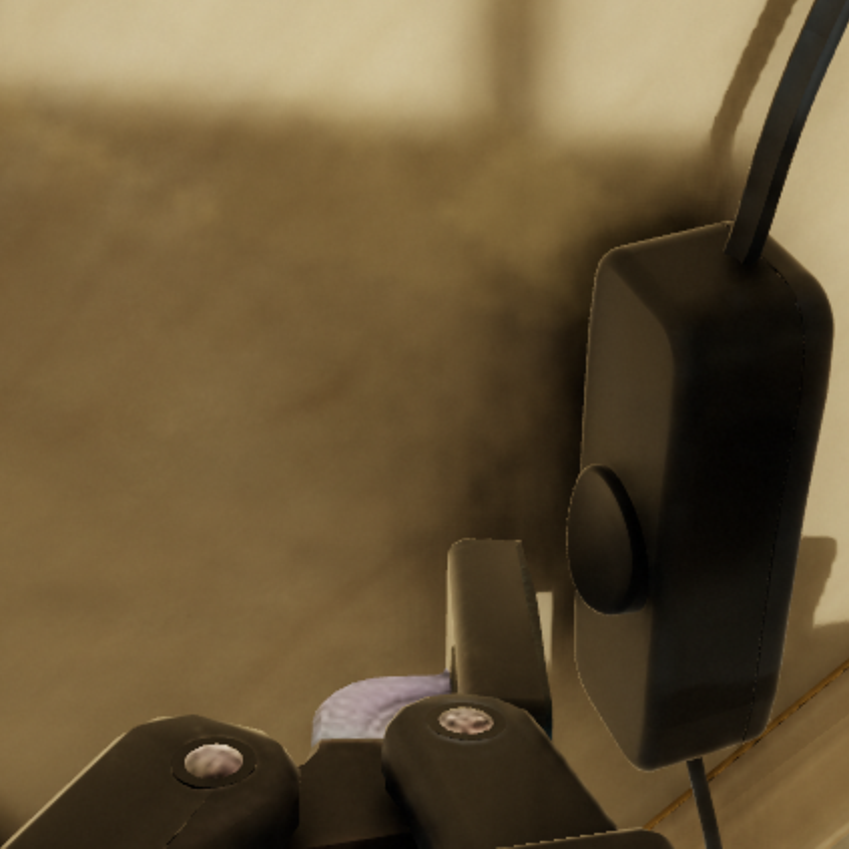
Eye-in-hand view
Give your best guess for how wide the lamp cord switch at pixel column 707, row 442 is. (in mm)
That'd be about 23 millimetres.
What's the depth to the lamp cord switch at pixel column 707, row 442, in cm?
Approximately 14.0 centimetres.
